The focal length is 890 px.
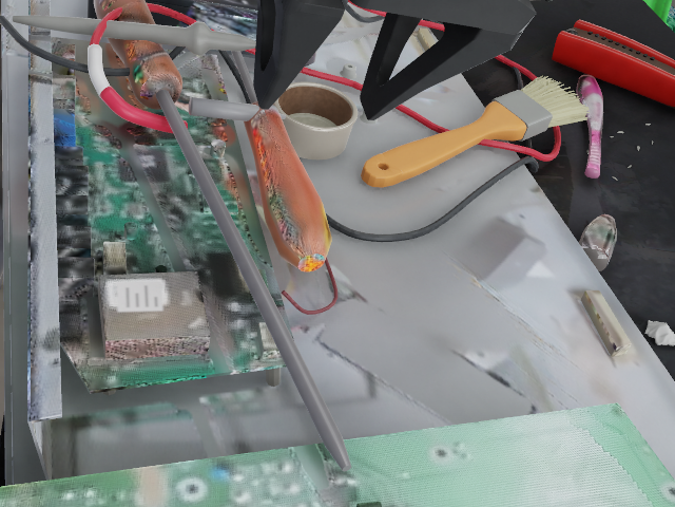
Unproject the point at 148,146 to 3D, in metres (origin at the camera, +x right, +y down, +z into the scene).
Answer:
(-0.092, -0.052, 0.433)

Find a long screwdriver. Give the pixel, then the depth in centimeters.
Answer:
(149, 86), 41.5 centimeters

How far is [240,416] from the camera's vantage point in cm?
34.5

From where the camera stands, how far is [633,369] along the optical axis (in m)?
0.407

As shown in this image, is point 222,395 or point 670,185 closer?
point 222,395

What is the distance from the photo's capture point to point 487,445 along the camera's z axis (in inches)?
12.28

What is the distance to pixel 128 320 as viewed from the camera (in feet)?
1.092

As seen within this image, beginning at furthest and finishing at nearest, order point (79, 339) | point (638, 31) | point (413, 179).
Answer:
point (638, 31) > point (413, 179) > point (79, 339)

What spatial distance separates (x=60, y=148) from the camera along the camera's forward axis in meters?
0.404

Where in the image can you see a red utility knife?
[589, 40]

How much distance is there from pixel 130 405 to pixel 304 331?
83mm

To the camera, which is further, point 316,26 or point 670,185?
point 670,185

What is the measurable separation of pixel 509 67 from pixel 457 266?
262 mm

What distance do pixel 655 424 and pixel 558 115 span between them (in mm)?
226

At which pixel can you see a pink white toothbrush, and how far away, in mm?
(592,95), 602 mm

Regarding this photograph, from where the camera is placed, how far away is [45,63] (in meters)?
0.426

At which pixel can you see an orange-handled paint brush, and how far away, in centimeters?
[506,110], 53.4 centimeters

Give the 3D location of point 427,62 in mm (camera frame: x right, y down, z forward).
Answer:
(34, -72, 337)

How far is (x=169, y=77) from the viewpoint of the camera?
41.7cm

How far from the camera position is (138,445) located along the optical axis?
12.85 inches

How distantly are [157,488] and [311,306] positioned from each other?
13.6 cm
